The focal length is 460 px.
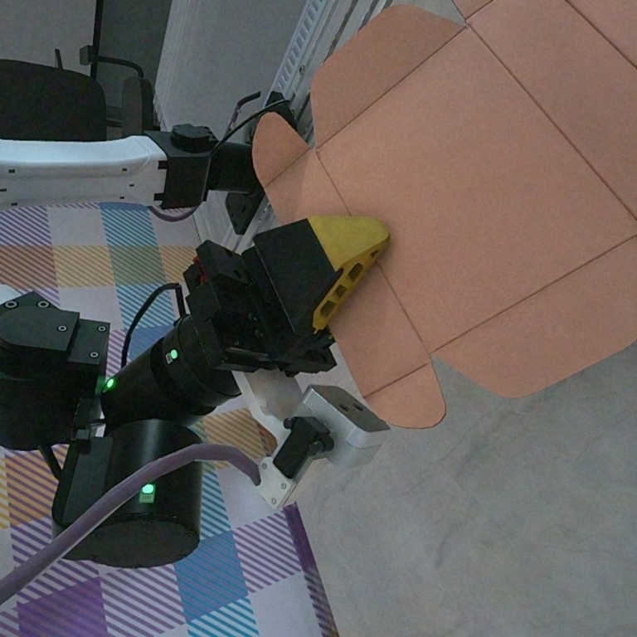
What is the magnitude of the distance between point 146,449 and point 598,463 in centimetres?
28.3

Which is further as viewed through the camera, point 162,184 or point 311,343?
point 162,184

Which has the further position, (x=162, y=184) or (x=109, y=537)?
(x=162, y=184)

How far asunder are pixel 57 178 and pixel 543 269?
0.431m

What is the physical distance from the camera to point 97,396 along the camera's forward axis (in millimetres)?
274

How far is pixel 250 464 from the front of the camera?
22.0cm

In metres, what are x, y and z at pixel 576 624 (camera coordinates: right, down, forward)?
(0.182, 0.216, 0.325)

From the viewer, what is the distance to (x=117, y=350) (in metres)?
0.737

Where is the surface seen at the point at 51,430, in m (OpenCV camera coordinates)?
(-0.159, 0.066, 0.275)

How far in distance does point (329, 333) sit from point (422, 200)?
0.281ft

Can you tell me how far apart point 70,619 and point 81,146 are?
534 millimetres

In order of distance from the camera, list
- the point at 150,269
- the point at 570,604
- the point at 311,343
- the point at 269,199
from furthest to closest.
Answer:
the point at 150,269 → the point at 570,604 → the point at 269,199 → the point at 311,343

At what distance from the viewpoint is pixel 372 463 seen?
1.645 feet

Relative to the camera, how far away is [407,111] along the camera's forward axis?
0.247 meters

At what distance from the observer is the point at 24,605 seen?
528 mm

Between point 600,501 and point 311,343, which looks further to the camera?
point 600,501

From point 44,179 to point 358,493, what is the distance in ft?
1.499

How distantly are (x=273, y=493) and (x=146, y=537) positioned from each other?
0.068 m

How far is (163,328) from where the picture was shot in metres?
0.793

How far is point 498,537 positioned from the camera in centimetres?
37.3

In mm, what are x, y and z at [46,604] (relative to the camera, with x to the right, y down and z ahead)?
(-317, 333, 537)

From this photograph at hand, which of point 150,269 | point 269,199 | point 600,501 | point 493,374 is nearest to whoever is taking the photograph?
point 493,374

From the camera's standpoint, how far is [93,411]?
266 mm
